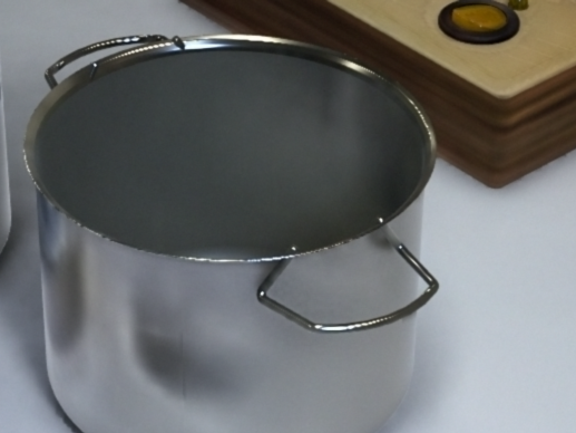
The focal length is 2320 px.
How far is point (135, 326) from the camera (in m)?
0.514
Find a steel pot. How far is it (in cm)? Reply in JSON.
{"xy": [157, 212], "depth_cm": 59.2}
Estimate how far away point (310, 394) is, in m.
0.526
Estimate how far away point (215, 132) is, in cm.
58.3
